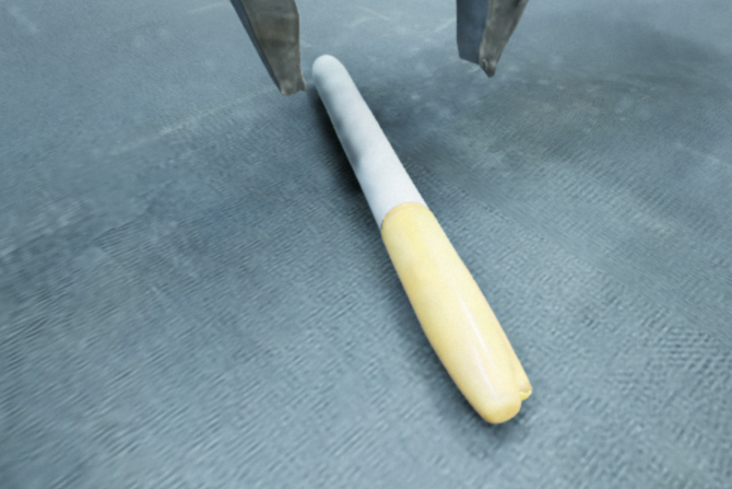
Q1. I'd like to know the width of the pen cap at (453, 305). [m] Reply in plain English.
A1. I'd say 0.014 m.

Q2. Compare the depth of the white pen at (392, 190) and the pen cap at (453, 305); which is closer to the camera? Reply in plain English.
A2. The pen cap is nearer.

